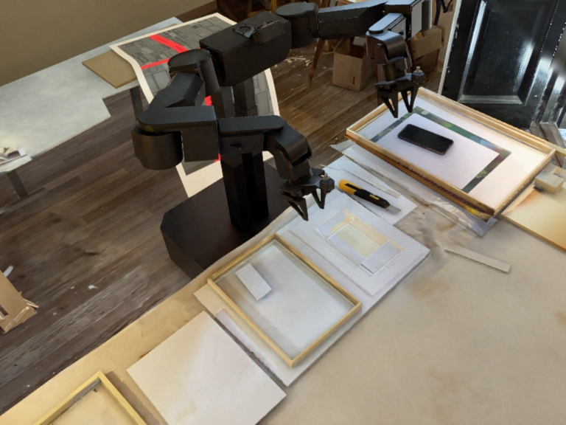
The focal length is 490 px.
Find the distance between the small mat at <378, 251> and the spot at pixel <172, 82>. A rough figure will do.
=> 0.7 metres.
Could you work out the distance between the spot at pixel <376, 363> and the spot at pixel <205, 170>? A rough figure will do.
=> 1.7 metres.
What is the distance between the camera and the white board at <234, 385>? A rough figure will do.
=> 1.0 metres.
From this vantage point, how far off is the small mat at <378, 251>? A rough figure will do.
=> 1.2 metres.
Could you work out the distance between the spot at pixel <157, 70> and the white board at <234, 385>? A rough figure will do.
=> 1.7 metres.
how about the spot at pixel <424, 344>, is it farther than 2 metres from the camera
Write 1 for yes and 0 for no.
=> 0
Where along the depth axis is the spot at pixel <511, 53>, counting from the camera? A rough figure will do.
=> 2.5 metres.
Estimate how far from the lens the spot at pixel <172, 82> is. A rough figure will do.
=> 1.2 metres.
